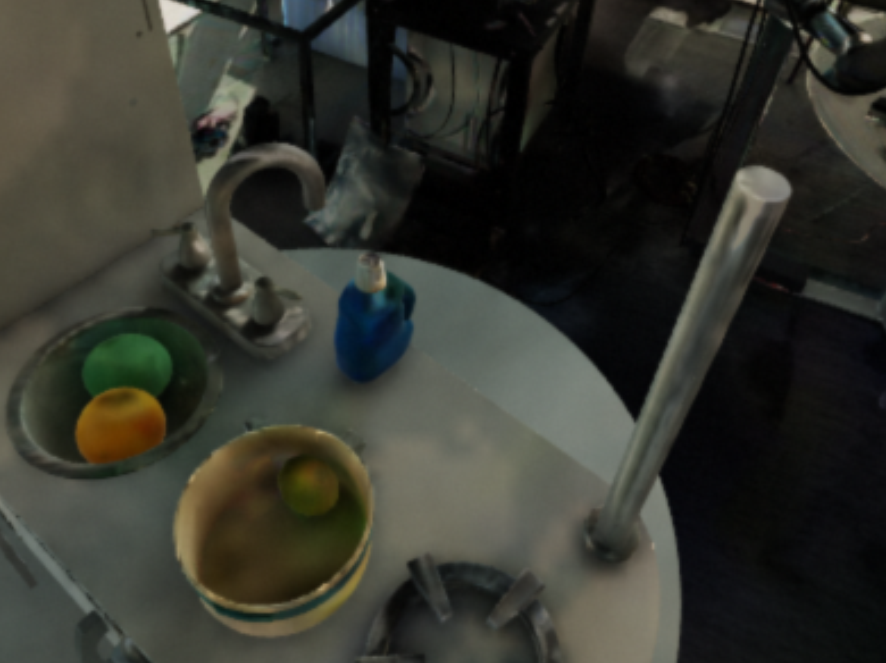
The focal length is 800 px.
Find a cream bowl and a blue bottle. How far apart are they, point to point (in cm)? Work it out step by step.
Cream bowl: pixel (228, 557), depth ≈ 54.5 cm
Blue bottle: pixel (371, 319), depth ≈ 62.9 cm
Difference across the image ≈ 17.4 cm
Depth difference = 62.9 - 54.5 = 8.4 cm
Distance = √(difference across the image² + depth difference²) = √(17.4² + 8.4²) = 19.3 cm
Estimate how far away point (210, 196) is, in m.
0.642
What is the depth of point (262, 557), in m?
0.547
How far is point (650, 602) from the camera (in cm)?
57.6
